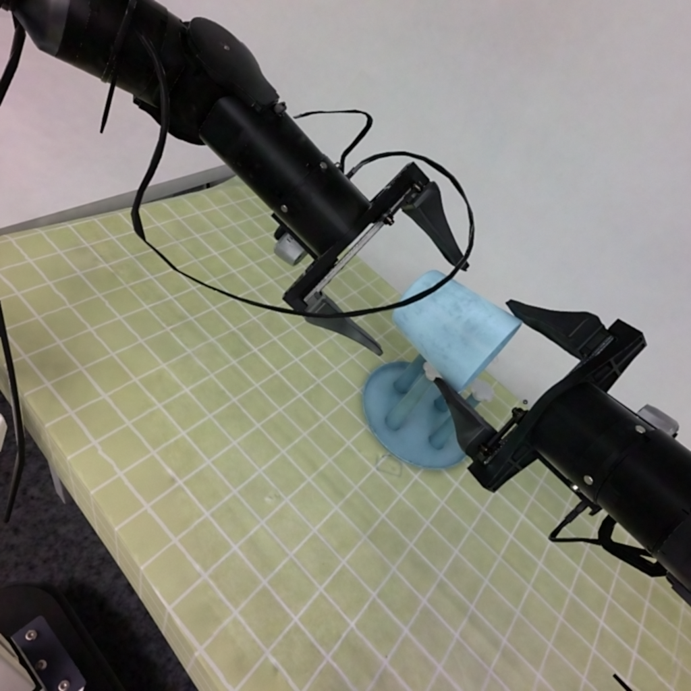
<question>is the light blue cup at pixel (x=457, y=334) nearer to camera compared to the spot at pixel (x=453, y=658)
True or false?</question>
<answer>True.</answer>
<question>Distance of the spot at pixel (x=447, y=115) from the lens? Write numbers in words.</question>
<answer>Sixty-eight centimetres.</answer>
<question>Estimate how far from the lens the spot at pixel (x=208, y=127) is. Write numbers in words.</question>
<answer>Thirty-two centimetres.</answer>
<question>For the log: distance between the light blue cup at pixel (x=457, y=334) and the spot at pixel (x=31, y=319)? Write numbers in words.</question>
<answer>Fifty-three centimetres.</answer>
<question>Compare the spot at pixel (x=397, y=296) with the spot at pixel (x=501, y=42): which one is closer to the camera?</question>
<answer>The spot at pixel (x=501, y=42).</answer>
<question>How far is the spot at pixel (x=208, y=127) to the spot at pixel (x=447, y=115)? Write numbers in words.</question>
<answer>Forty-seven centimetres.</answer>
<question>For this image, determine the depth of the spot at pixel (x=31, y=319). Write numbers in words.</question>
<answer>Fifty-eight centimetres.</answer>
